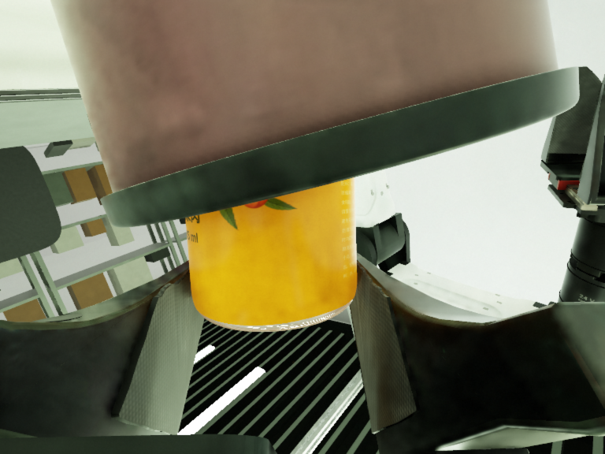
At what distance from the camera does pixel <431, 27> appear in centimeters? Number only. 6.7
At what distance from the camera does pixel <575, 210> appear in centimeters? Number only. 53.5
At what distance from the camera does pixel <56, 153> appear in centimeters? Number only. 148.0
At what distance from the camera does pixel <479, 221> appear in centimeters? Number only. 64.1
